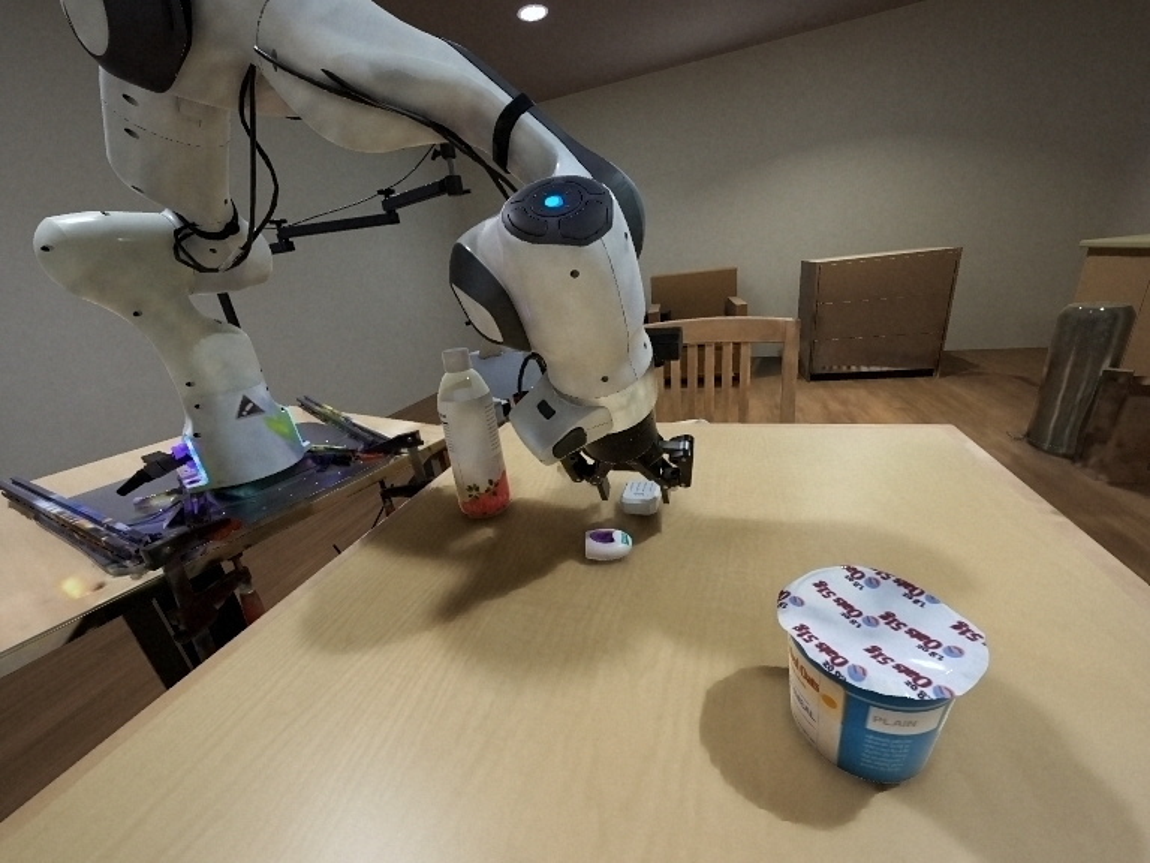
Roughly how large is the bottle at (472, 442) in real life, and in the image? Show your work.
Real span ≈ 18.5 cm
Endpoints: (459, 371), (486, 518)
Apparent span = √((486 − 459)² + (518 − 371)²) = 149 px
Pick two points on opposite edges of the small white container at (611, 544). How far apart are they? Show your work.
Real span ≈ 4.7 cm
Endpoints: (585, 544), (631, 544)
Apparent span = 631 − 585 = 46 px
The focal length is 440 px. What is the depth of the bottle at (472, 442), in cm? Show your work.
Distance = focal length × real span ÷ apparent span = 440 × 18.5 ÷ 149 = 54.6 cm
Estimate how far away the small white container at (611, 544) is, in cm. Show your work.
Distance = focal length × real span ÷ apparent span = 440 × 4.7 ÷ 46 = 45.0 cm
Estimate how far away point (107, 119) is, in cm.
48.1
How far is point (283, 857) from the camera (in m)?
0.244
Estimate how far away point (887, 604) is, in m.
0.259
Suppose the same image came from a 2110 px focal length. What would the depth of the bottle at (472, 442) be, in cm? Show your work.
Distance = focal length × real span ÷ apparent span = 2110 × 18.5 ÷ 149 = 262.0 cm
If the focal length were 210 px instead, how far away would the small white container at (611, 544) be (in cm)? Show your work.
Distance = focal length × real span ÷ apparent span = 210 × 4.7 ÷ 46 = 21.5 cm
